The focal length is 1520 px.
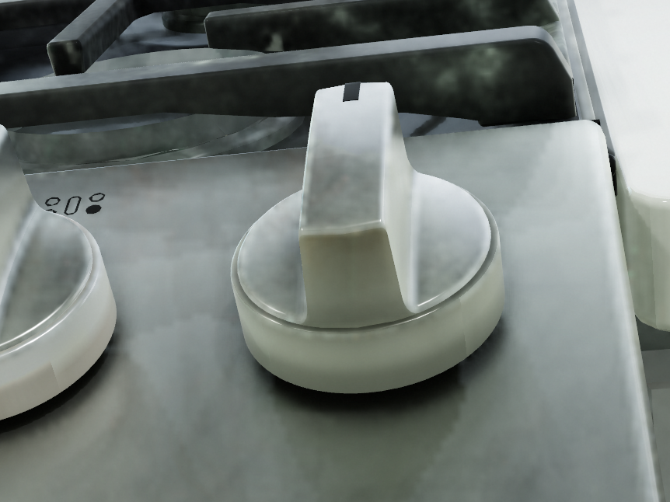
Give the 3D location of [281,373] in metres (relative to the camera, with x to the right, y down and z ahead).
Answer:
(-0.010, 0.022, 0.278)

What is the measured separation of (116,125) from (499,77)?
19.7cm

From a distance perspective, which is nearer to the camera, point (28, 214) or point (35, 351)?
point (35, 351)

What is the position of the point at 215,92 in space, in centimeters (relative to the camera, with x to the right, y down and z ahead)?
(-2.9, -3.8, 36.2)

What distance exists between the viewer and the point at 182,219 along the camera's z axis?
0.333m

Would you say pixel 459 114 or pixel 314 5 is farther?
pixel 314 5

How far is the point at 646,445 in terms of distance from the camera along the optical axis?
258mm

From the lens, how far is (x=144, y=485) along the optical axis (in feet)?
0.875

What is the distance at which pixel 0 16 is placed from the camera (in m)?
0.488

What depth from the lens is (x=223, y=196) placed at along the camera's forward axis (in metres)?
0.338

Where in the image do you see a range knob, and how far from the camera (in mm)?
(373, 266), 258 mm

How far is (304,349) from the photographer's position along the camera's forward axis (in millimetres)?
269

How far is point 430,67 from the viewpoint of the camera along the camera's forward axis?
355 millimetres

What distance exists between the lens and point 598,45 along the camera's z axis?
448 millimetres

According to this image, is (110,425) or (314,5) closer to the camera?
(110,425)

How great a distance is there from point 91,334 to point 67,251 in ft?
0.059

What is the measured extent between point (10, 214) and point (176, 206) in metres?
0.051

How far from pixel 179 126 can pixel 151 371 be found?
6.86 inches
